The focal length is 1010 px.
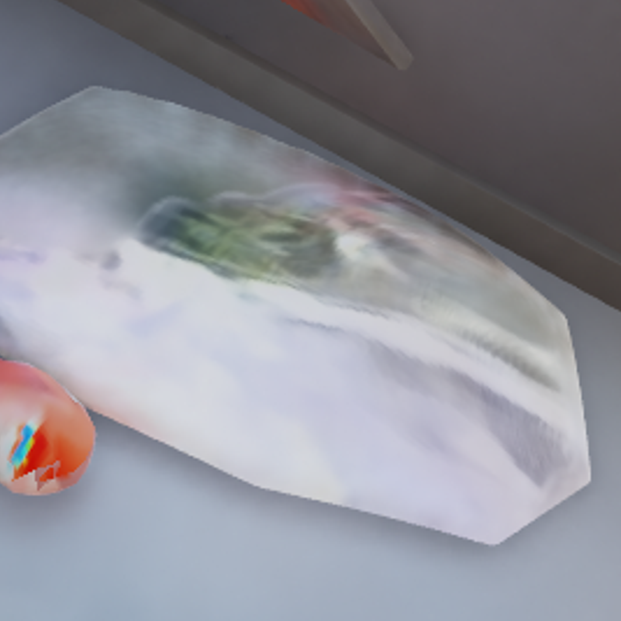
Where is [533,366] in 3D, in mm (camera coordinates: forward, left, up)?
(681, -147, -38)

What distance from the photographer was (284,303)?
629mm

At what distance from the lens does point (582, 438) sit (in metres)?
0.678

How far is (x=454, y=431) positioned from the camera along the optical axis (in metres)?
0.625

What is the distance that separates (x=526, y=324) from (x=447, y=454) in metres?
0.131

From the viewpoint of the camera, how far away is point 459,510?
60.9 centimetres

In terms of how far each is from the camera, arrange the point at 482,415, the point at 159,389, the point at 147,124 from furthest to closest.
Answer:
1. the point at 147,124
2. the point at 482,415
3. the point at 159,389

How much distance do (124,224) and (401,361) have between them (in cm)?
19.3

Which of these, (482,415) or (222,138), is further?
(222,138)

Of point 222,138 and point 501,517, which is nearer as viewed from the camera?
point 501,517

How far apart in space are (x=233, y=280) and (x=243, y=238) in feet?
0.105

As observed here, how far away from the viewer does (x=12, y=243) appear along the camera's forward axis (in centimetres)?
62.6

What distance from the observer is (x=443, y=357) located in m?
0.642

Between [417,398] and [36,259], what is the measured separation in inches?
9.81

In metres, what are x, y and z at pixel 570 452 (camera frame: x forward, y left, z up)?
(0.661, -0.168, -0.092)

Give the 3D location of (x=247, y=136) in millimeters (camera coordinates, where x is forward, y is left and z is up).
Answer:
(753, 46, 125)

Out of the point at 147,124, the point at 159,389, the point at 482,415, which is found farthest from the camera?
the point at 147,124

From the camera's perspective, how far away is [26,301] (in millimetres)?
606

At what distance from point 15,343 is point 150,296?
0.281 ft

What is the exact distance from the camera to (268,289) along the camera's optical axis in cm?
63.2

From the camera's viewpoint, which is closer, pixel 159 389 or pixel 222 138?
pixel 159 389

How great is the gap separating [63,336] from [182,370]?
0.074m

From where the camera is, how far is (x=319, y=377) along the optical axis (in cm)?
61.3
